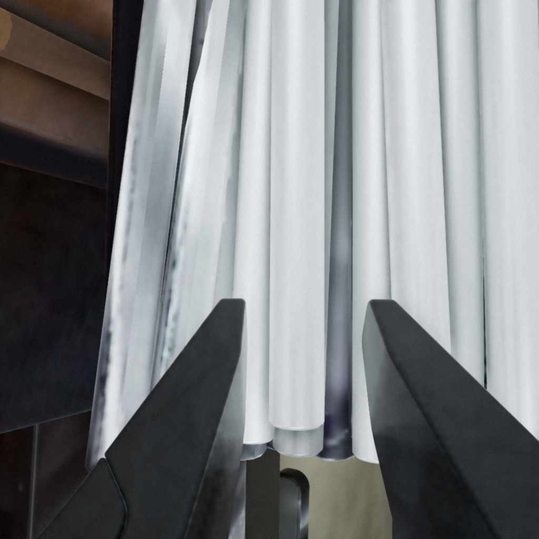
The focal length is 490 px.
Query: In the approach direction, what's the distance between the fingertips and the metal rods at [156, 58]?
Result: ~0.064 m
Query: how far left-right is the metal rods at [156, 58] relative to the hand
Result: left 0.034 m
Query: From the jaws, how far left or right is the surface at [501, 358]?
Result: right 0.048 m
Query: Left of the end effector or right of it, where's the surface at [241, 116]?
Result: left
